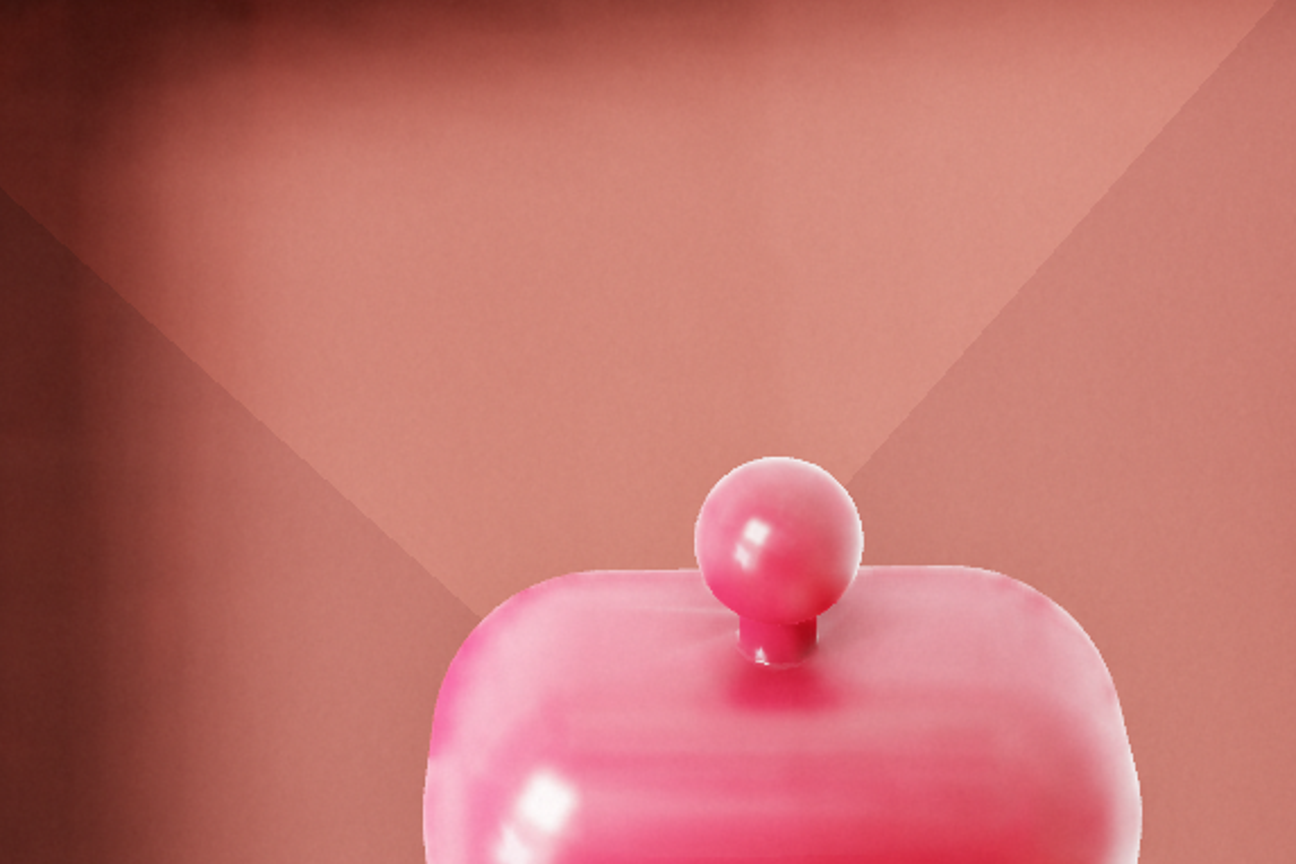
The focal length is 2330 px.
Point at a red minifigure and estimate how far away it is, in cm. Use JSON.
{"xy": [648, 862], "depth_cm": 5.2}
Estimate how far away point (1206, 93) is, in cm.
15.2
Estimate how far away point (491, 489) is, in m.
0.150
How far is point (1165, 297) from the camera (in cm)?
15.0
